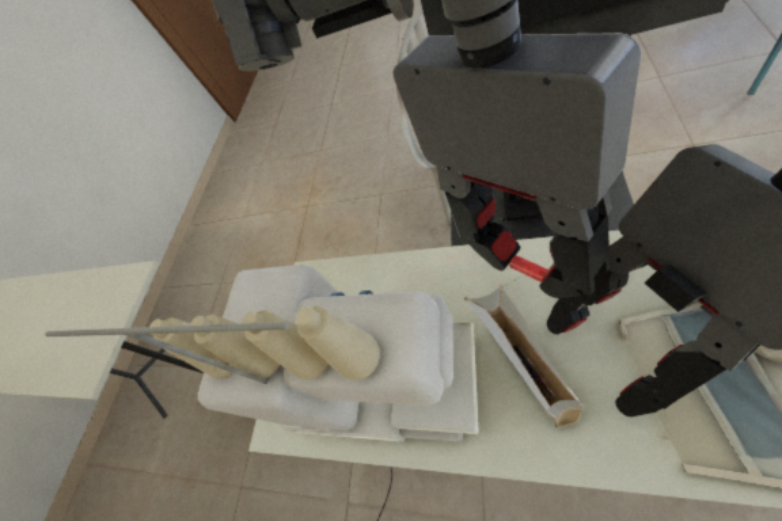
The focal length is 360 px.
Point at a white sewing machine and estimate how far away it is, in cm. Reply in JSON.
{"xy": [406, 381], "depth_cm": 35.2}
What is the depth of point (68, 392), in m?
0.894
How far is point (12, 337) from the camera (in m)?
1.097
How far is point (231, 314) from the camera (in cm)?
47.6
